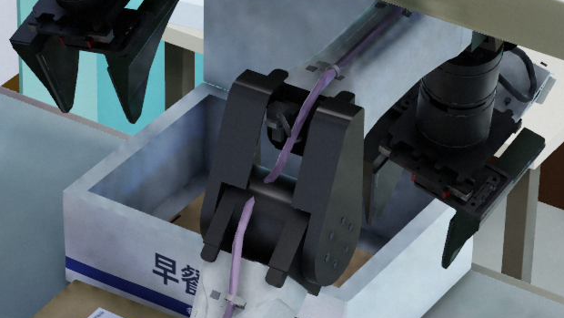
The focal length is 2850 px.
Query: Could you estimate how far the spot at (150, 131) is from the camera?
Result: 240 cm
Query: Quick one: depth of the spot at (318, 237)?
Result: 188 cm
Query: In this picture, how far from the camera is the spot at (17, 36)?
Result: 234 cm
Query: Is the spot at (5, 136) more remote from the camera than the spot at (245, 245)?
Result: yes
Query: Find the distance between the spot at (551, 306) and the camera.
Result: 236 cm
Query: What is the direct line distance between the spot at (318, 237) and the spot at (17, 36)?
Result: 55 cm
